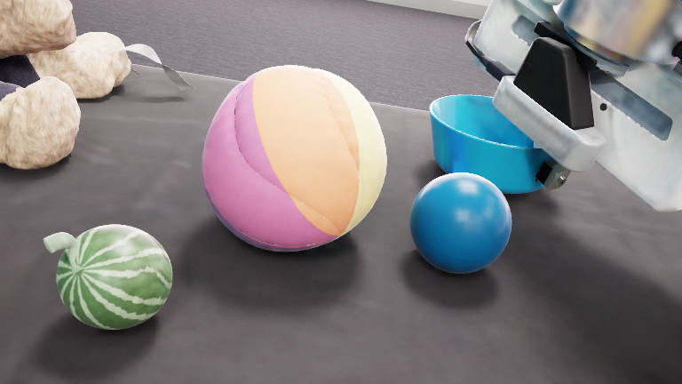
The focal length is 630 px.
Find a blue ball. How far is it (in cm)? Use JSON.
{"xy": [469, 221], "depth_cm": 35.8}
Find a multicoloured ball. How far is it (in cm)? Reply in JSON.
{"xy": [315, 153], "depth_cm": 32.9}
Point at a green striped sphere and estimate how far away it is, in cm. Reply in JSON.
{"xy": [119, 274], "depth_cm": 27.2}
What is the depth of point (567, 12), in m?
0.394
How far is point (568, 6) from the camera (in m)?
0.394
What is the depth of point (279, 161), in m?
0.328
